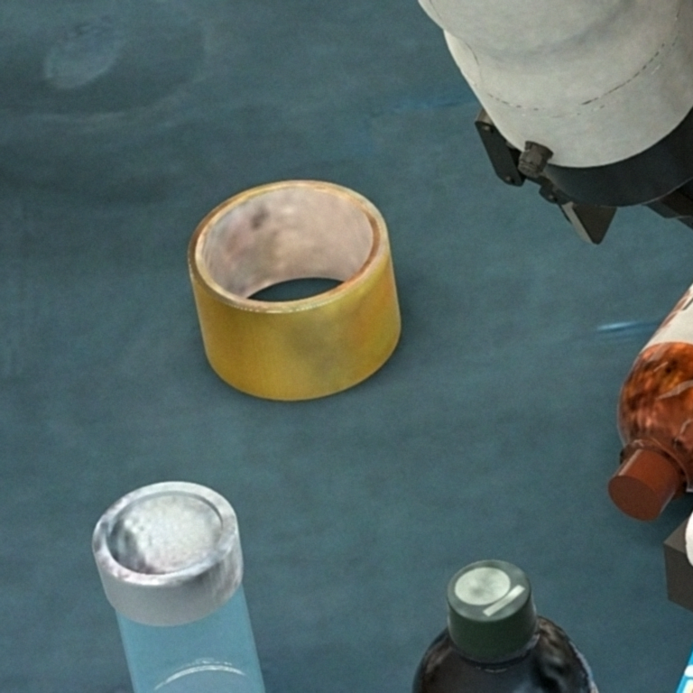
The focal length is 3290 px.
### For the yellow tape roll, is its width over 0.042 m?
Yes

